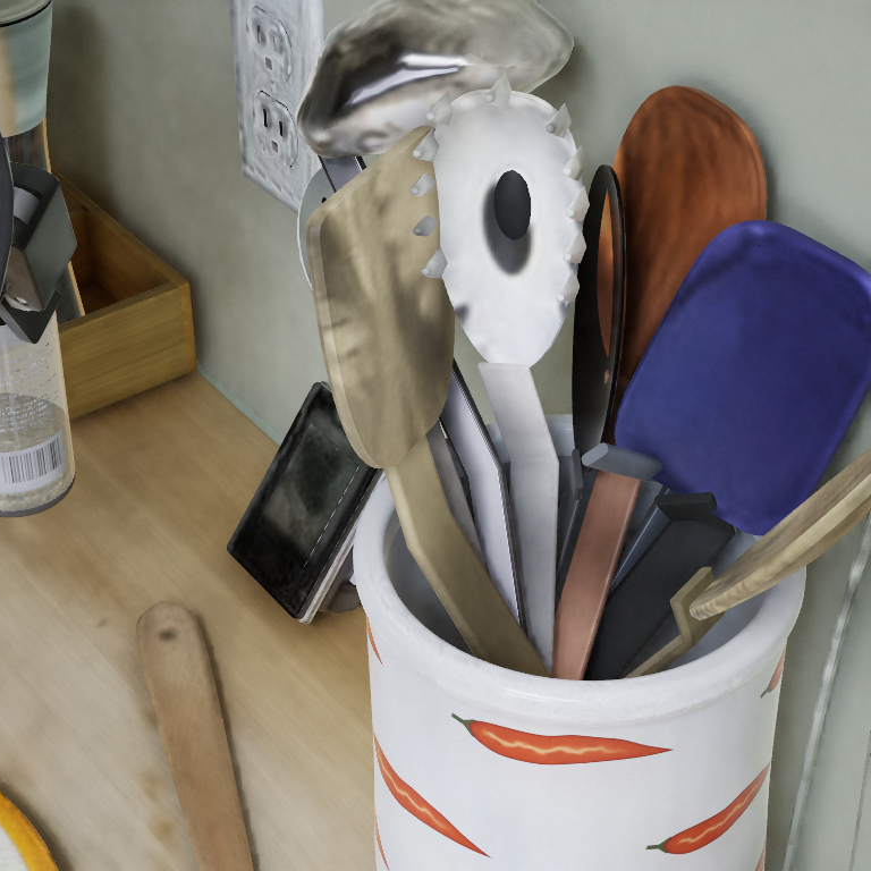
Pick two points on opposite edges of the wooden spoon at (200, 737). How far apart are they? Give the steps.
True size ≈ 2.6 cm
Endpoints: (163, 746), (225, 731)
Size in pixels = sqrt((225 - 163)^2 + (746 - 731)^2) = 64 px
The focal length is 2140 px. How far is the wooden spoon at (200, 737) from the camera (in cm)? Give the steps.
Distance = focal length * true size / size in pixels = 2140 * 2.6 / 64 = 86.9 cm
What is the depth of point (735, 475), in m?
0.680
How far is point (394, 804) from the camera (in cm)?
71.6
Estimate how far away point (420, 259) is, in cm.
66.8
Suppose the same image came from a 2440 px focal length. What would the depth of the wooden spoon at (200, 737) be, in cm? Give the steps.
Distance = focal length * true size / size in pixels = 2440 * 2.6 / 64 = 99.1 cm
